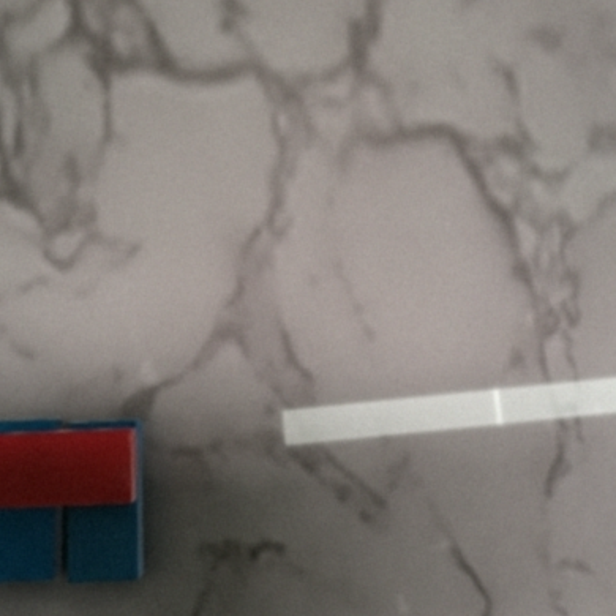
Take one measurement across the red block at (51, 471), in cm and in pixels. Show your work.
Actual span ≈ 1.9 cm
Edge pixels: (50, 431), (53, 505)
Span in pixels = √((53 - 50)² + (505 - 431)²) = 74 px
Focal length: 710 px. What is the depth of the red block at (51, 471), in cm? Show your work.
Depth = focal length × actual span / span in pixels = 710 × 1.9 / 74 = 18.2 cm
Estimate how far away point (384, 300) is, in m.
0.209
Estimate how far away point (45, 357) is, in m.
0.205
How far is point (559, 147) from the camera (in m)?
0.215
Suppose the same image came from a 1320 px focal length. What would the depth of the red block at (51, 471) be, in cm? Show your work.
Depth = focal length × actual span / span in pixels = 1320 × 1.9 / 74 = 33.9 cm
